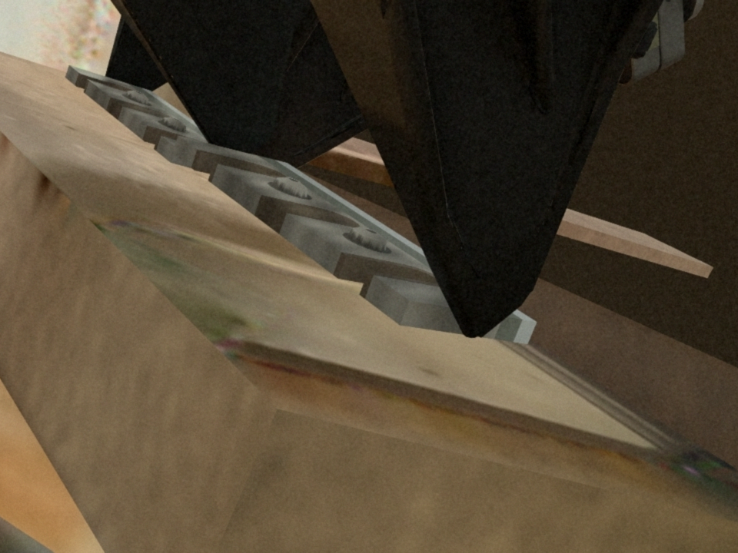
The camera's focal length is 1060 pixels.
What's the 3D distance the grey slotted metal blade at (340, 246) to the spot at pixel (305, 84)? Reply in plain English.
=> Just about 9.9 centimetres.
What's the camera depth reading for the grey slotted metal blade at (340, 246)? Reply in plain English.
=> Estimated at 17.2 centimetres.
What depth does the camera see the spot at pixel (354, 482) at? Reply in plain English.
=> I'd estimate 13.2 centimetres.
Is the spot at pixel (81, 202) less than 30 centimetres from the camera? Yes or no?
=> yes
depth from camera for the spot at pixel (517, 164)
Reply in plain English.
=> I'd estimate 14.7 centimetres.
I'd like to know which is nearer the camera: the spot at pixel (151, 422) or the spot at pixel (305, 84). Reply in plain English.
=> The spot at pixel (151, 422) is closest.
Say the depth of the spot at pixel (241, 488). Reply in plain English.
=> Roughly 12.7 centimetres from the viewpoint.
